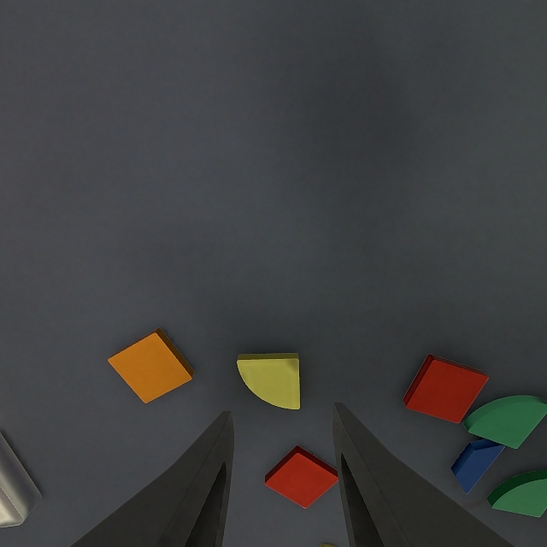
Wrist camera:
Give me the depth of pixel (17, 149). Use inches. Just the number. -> 4
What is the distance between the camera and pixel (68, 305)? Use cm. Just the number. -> 12
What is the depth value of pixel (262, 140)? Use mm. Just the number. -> 102
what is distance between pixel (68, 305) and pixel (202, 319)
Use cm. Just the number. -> 5
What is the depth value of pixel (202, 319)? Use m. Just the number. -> 0.12
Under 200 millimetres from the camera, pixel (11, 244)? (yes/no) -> Yes.
